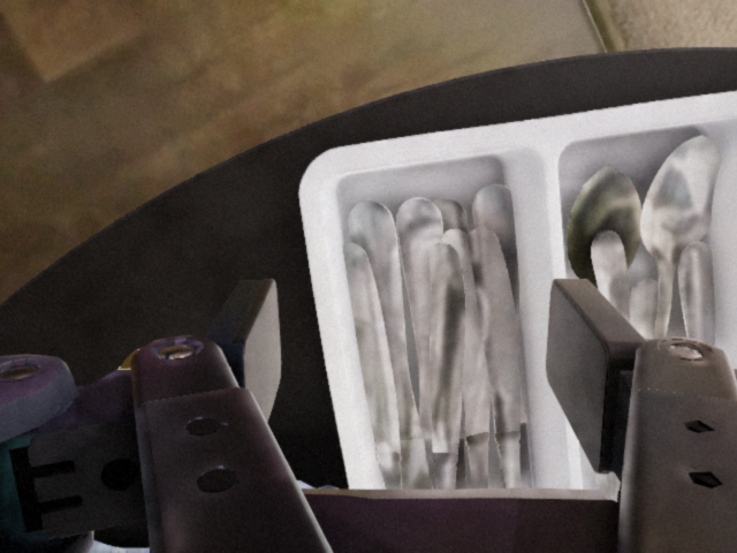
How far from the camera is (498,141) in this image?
26.1 cm

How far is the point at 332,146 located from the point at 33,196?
2.842ft

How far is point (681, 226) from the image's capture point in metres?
0.315

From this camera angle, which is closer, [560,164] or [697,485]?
[697,485]

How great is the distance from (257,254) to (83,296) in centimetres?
8.3

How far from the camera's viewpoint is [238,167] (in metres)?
0.305

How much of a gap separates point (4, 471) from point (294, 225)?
23.4 centimetres

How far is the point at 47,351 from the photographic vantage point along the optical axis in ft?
1.050

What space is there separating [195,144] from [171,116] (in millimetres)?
52

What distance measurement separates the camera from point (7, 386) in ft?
0.263

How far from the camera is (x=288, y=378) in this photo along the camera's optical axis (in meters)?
0.329

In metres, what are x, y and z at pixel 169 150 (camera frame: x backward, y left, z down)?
(-1.013, 0.297, -0.188)

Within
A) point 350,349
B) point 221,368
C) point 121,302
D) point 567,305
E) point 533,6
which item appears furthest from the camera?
point 533,6

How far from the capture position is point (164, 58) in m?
0.983

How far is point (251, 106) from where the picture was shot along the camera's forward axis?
3.294 feet

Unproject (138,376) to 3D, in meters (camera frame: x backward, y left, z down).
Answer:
(-0.083, 0.028, 0.012)

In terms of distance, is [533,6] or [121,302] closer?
[121,302]

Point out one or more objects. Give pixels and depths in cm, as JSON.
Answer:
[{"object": "spoon", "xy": [679, 191], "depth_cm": 30.9}, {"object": "knife", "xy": [499, 320], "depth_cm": 31.2}]
